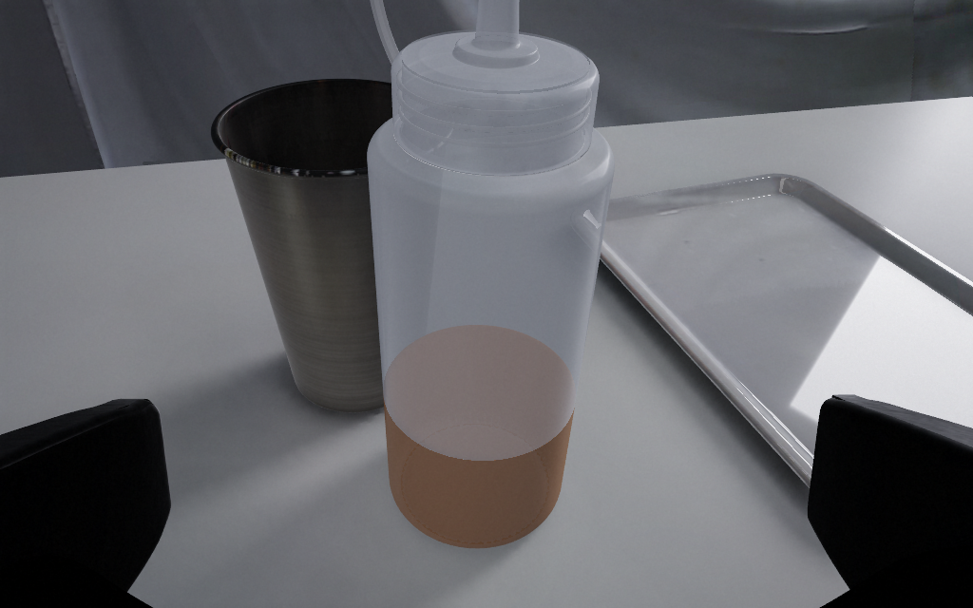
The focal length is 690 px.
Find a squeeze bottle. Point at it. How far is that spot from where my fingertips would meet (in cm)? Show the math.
Where the fingertips would meet: at (489, 454), depth ≈ 10.6 cm
Squeeze bottle: at (448, 303), depth ≈ 18.4 cm
Ahead = object depth - fingertip depth = 18.4 - 10.6 = 7.8 cm
Right of the fingertips ≈ -1.0 cm
Down from the fingertips ≈ -2.3 cm
Straight-line distance = sqrt(ahead^2 + right^2 + down^2) = sqrt(7.8^2 + (-1.0)^2 + (-2.3)^2) = 8.2 cm
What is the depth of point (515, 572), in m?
0.248
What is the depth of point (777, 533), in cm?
26.6
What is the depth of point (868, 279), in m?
0.401
